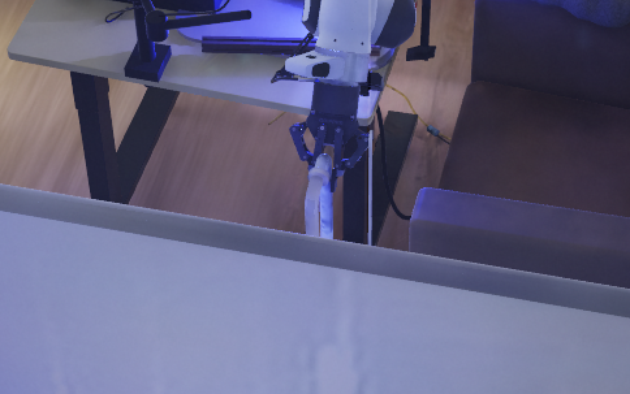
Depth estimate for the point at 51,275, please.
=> approx. 1.77 m
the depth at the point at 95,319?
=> approx. 1.81 m
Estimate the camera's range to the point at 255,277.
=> approx. 1.70 m
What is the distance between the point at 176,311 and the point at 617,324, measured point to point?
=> approx. 0.44 m
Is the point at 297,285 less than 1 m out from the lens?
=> no
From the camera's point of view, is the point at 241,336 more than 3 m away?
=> no
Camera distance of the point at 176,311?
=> approx. 1.77 m
